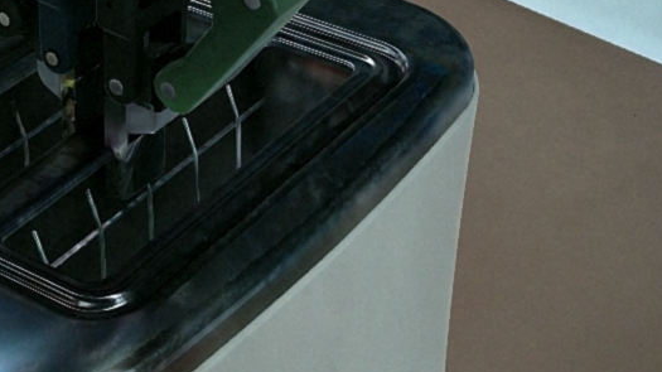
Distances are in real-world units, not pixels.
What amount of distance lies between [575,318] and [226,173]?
24.6 centimetres

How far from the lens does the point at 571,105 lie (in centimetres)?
87.9

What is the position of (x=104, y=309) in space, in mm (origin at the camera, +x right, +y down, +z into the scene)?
(-60, 33, 412)

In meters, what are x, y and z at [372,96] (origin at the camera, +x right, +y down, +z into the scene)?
(0.013, -0.029, 0.503)

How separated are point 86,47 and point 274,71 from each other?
90 mm

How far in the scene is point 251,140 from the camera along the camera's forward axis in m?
0.559

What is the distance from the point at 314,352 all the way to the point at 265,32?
10.7cm

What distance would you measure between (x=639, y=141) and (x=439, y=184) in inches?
14.27

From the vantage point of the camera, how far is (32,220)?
0.456 metres

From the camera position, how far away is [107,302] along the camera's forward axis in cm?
41.2

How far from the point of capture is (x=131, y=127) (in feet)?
1.525

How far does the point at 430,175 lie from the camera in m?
0.506

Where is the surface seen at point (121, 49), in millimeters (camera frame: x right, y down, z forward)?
(-60, -39, 444)

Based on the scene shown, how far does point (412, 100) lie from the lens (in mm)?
501

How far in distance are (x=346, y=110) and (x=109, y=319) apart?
0.407ft

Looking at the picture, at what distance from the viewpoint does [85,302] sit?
411 millimetres

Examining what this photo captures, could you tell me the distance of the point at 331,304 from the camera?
18.38 inches
